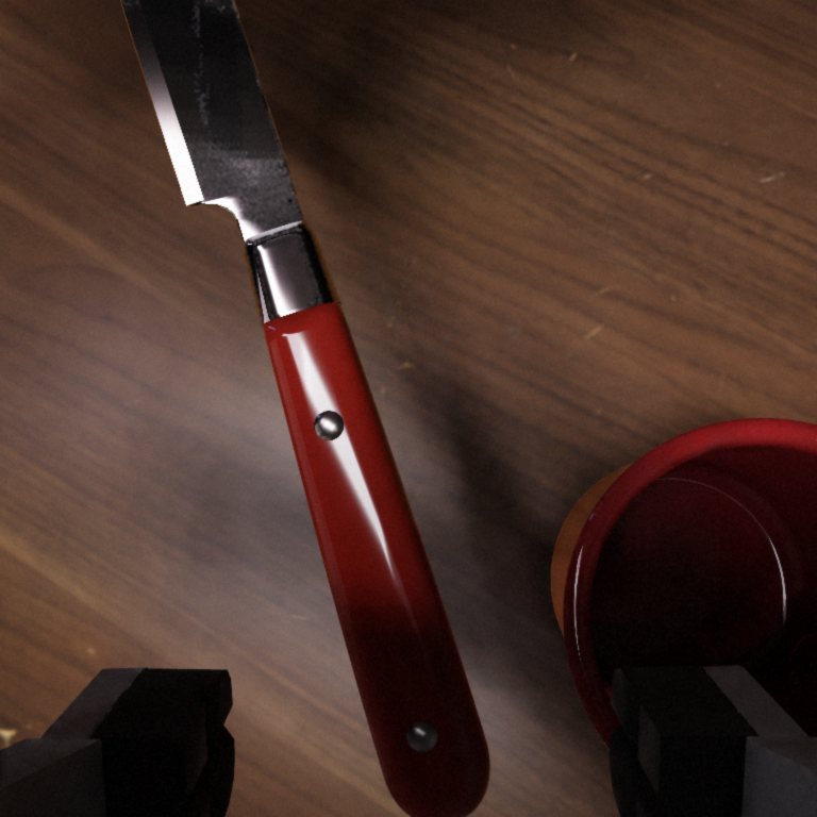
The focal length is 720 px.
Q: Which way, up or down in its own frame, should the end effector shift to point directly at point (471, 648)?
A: down
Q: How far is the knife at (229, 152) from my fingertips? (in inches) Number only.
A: 3.6
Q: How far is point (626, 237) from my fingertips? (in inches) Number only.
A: 8.1
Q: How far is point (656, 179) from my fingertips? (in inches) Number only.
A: 8.8
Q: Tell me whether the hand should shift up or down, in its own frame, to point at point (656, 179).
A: up
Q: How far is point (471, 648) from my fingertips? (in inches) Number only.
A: 6.3
